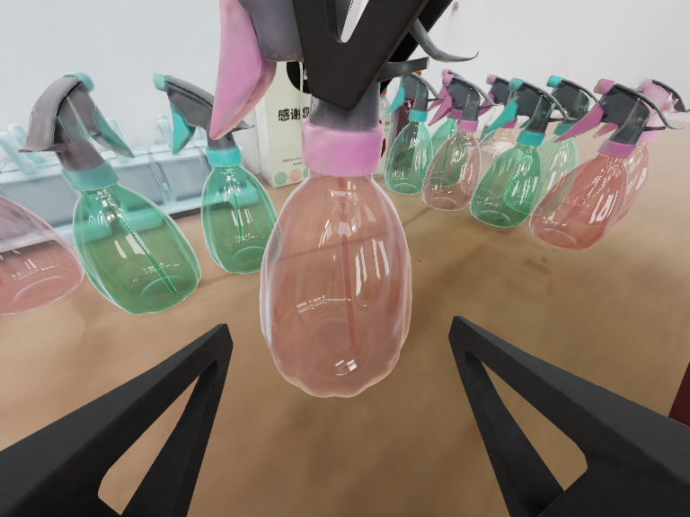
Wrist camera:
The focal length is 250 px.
The pink spray bottle at (x=306, y=276) sits 9.8 cm from the camera.
Relative to the camera, the green spray bottle at (x=128, y=258) sits at a depth of 21.5 cm.
The surface at (x=71, y=162) has a depth from the camera of 18.4 cm.
Measured from the camera, the surface at (x=331, y=40) is 6.5 cm away.
The distance between the lens and the surface at (x=339, y=153) is 8.5 cm.
The surface at (x=482, y=355) is at a depth of 9.1 cm.
The surface at (x=316, y=96) is at a depth of 7.6 cm.
